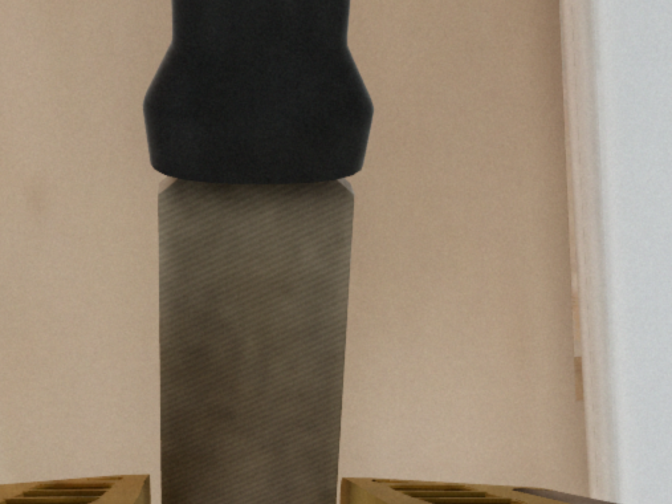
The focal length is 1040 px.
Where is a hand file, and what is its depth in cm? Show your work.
Pixel: (281, 141)
Edge pixels: (143, 106), (373, 106)
Apparent size = 373 - 143 = 230 px
Real size: about 2.9 cm
Distance = focal length * real size / apparent size = 1040 * 2.9 / 230 = 13.1 cm
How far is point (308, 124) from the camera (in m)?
0.126
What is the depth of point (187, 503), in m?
0.154
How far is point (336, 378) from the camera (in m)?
0.147
